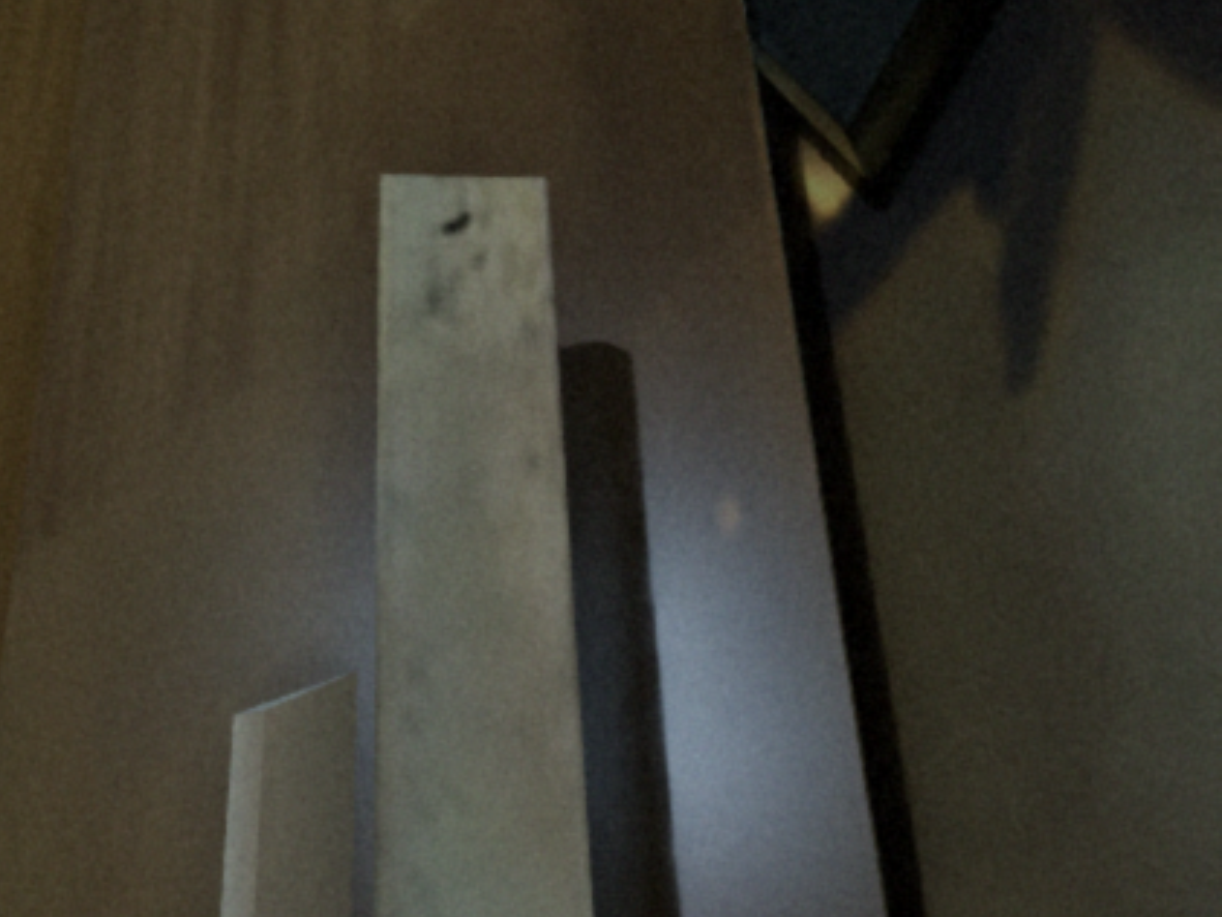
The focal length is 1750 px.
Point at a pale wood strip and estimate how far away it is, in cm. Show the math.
Pixel: (465, 526)
Opposite edges: (374, 684), (576, 684)
Size in the image = 576 - 374 = 202 px
Physical size ≈ 2.0 cm
Depth = focal length × physical size / size in the image = 1750 × 2.0 / 202 = 17.3 cm
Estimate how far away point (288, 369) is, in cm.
23.9
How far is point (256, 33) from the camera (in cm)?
27.6
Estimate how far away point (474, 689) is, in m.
0.18
